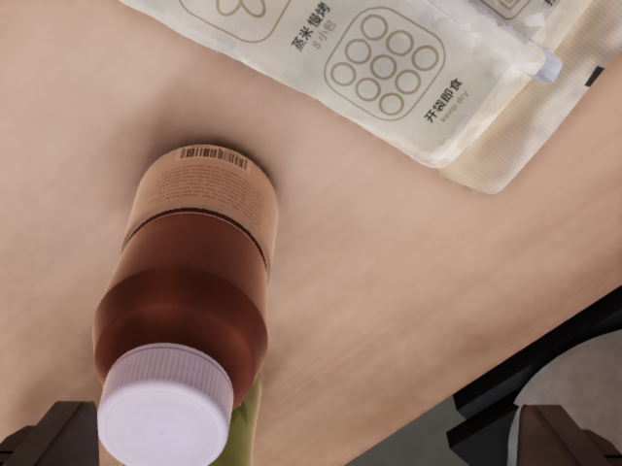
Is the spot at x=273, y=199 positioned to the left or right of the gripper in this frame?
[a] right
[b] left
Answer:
b
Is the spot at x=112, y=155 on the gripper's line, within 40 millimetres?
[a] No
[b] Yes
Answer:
a
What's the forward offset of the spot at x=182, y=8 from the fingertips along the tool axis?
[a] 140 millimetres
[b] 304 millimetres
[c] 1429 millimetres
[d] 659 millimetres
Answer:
a
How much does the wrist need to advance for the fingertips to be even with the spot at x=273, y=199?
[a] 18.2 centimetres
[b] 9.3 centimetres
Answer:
a
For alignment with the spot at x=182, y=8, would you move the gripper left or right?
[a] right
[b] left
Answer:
b
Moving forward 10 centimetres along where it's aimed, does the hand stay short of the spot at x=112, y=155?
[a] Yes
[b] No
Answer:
a
